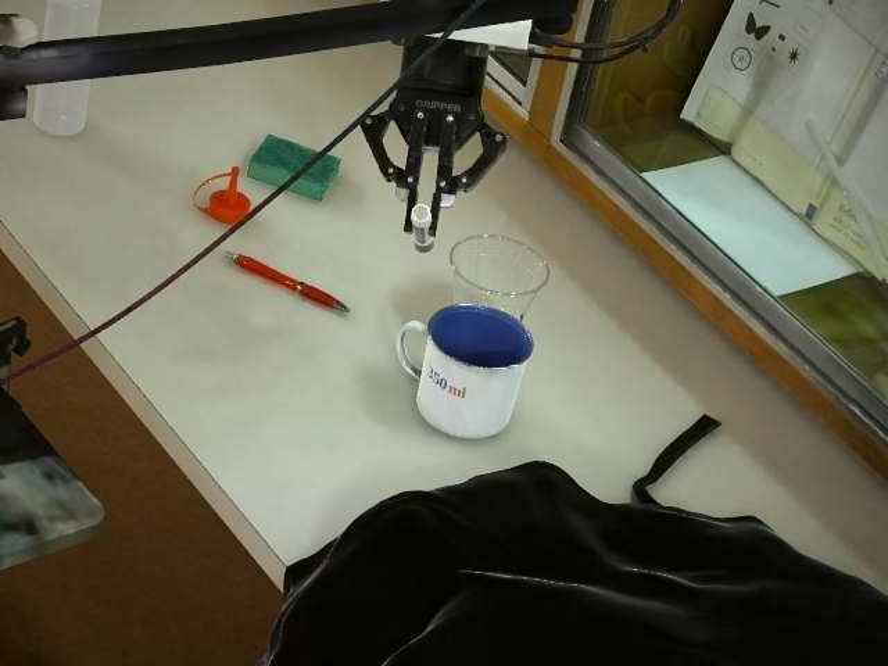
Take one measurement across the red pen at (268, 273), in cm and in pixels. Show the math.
True size ≈ 14.0 cm
Endpoints: (223, 252), (349, 311)
Size in the image = √((349 - 223)² + (311 - 252)²) = 139 px
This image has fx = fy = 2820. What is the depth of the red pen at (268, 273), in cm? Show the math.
Depth = focal length · true size / size in the image = 2820 · 14.0 / 139 = 284.0 cm
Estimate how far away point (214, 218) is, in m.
2.772
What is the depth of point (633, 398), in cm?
266.5
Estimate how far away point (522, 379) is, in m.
2.657
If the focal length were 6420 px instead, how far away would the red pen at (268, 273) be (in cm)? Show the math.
Depth = focal length · true size / size in the image = 6420 · 14.0 / 139 = 646.6 cm
